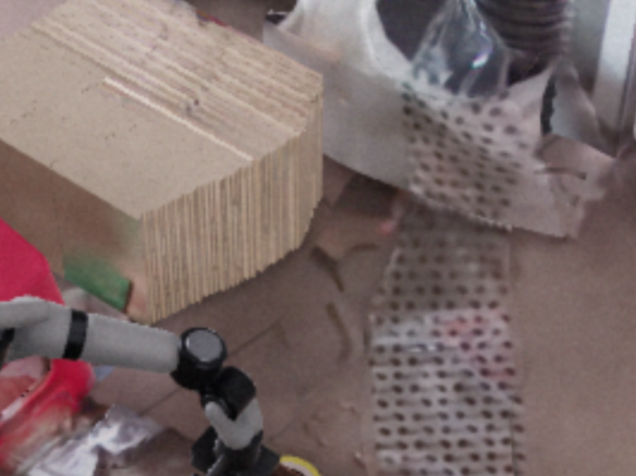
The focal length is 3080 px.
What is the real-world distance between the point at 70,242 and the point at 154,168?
23.0 centimetres

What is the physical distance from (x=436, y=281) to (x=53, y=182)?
601 mm

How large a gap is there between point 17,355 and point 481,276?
92.4 cm

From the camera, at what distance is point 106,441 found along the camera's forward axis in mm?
4394

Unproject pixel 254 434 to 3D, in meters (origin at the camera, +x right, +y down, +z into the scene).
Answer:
(-0.081, 0.249, 3.920)

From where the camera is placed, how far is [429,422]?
4.429 meters

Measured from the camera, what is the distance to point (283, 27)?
4.514 metres

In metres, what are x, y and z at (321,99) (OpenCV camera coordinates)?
(0.005, -0.197, 4.367)

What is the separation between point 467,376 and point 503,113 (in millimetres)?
385

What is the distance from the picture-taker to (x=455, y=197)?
14.884 ft

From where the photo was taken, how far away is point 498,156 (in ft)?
14.659

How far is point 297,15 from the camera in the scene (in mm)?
4496

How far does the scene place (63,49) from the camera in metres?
4.363

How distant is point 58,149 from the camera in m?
4.282
